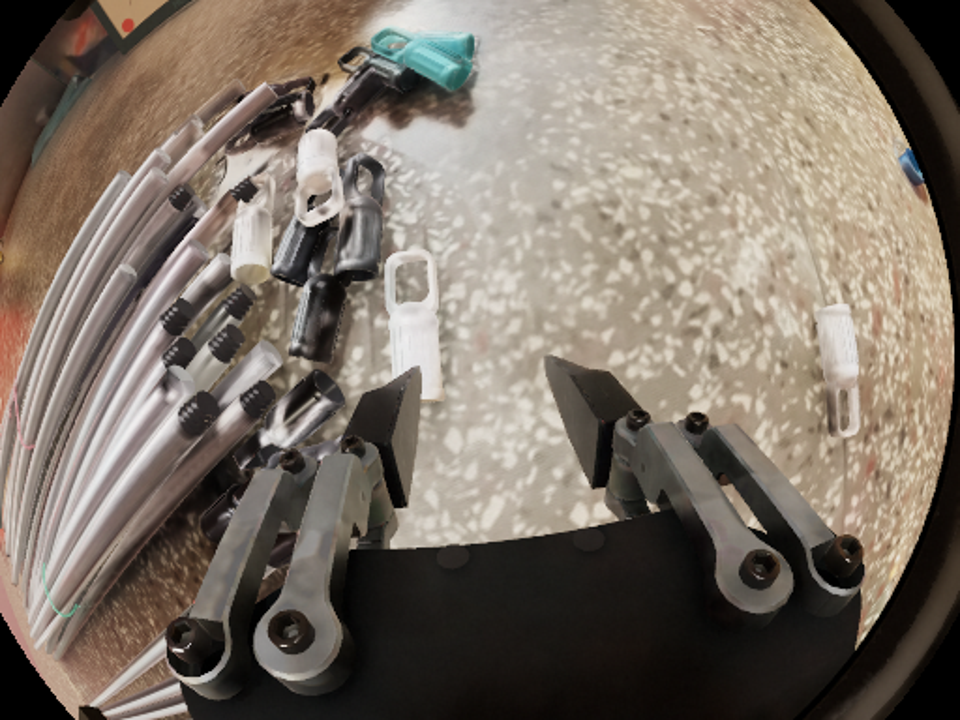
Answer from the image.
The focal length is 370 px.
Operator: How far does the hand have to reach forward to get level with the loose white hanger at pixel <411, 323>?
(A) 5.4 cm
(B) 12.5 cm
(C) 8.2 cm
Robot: A
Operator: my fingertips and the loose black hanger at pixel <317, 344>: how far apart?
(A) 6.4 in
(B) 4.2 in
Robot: B
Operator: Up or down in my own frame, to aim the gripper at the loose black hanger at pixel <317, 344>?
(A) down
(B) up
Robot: A
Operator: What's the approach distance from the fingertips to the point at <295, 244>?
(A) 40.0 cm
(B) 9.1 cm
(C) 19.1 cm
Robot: B
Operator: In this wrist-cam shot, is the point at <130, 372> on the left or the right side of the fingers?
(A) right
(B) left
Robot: B
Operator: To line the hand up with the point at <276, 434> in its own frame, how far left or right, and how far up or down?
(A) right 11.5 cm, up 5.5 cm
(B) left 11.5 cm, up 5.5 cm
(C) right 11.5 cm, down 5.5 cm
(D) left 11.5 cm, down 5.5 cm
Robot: D
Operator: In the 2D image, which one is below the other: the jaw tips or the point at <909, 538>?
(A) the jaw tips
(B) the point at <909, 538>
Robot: B
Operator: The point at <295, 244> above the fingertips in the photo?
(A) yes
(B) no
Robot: A
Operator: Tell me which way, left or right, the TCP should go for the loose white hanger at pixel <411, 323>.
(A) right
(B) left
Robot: B
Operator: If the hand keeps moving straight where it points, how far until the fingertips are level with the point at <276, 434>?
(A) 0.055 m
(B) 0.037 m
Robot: B
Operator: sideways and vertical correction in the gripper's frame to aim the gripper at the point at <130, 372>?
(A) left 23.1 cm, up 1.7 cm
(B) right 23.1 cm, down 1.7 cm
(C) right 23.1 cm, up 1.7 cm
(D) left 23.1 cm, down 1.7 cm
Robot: D
